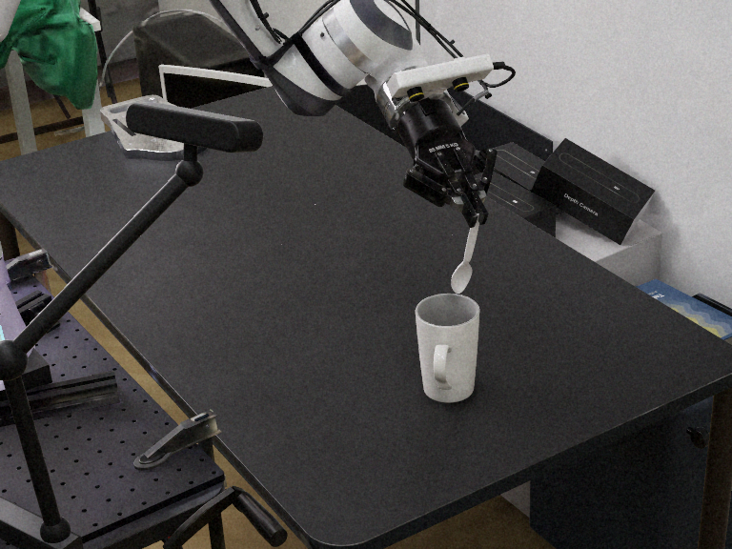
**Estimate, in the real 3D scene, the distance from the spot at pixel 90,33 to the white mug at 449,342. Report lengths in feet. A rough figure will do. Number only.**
6

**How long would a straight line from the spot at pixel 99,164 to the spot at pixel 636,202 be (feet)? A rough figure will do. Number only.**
3

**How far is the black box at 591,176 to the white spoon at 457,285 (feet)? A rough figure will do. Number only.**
3

